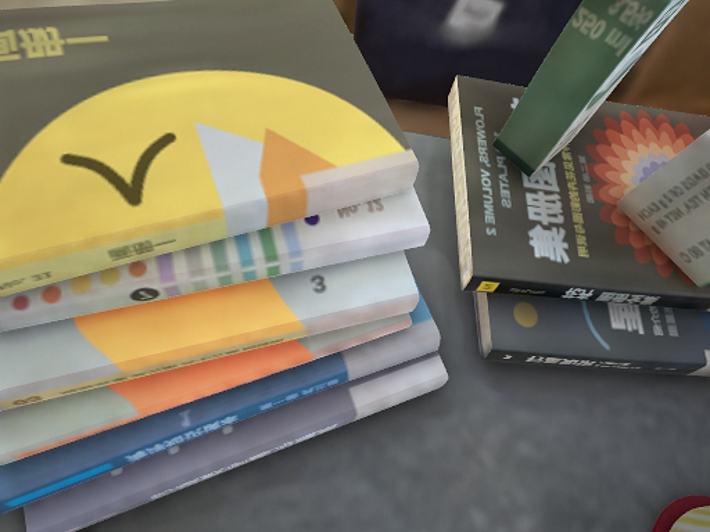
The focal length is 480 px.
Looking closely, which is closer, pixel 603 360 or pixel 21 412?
pixel 21 412

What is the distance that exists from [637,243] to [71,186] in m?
0.34

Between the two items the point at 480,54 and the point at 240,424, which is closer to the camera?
the point at 240,424

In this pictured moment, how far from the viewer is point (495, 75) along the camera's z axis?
768mm

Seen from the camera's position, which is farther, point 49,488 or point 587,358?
point 587,358

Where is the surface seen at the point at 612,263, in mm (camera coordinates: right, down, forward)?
(171, -1, 317)

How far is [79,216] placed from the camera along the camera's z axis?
20.1 cm

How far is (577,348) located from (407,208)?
0.503 ft

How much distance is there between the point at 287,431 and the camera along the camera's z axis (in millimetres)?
263

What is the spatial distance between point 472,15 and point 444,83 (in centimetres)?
11.3

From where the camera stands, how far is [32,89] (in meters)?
0.22

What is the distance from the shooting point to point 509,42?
729 mm

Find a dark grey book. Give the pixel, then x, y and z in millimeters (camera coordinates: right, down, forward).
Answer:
[595,347], at (158, 53, 312)

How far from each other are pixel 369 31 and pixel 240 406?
657 millimetres

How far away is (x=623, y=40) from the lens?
0.772 ft

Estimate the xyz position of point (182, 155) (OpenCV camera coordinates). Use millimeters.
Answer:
(-81, -52, 223)

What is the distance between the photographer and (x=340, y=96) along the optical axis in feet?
0.83

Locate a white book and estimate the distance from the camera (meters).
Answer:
(352, 233), 0.245 meters

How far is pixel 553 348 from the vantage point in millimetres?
306
